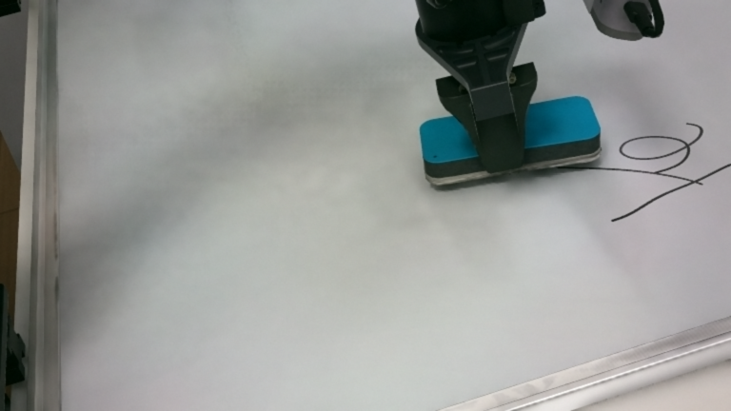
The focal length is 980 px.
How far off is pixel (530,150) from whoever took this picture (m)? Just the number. 0.591
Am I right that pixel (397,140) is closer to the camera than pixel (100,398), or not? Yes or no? no
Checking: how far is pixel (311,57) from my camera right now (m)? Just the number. 0.781
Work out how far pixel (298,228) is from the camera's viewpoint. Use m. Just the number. 0.603
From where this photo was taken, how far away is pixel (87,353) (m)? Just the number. 0.543
